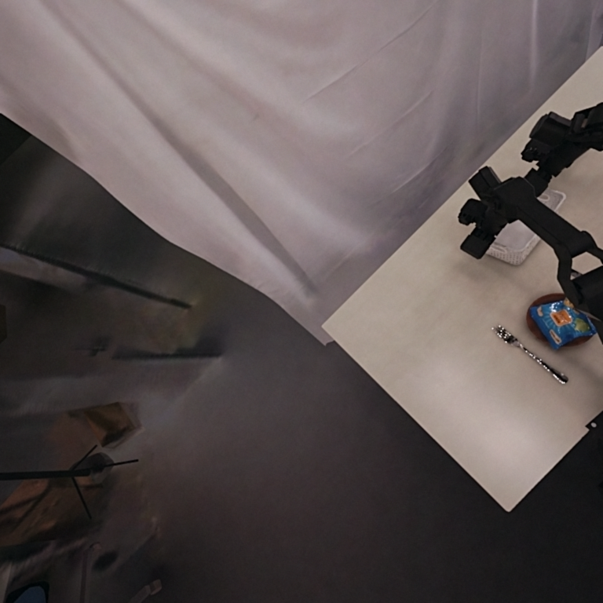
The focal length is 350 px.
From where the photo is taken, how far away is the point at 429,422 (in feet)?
3.057

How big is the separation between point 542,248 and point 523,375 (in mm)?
385

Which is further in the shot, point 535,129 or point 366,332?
point 366,332

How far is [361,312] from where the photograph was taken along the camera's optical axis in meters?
1.164

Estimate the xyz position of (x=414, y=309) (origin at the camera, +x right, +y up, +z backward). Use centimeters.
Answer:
(35.4, -2.6, -108.8)

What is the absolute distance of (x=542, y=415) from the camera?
2.735 feet

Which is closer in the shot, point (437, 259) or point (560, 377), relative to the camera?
point (560, 377)

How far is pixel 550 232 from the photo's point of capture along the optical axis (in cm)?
64.4

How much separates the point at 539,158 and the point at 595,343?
19.10 inches

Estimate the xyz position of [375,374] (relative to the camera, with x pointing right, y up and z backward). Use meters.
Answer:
(0.225, -0.222, -1.051)

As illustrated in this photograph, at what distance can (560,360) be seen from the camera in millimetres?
867

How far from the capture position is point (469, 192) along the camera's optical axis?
1.185 m

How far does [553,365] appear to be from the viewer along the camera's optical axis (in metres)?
0.868

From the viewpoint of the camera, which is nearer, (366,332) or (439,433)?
(439,433)

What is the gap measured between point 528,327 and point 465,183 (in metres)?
0.559

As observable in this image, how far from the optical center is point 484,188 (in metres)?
0.816

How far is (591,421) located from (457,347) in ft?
1.065

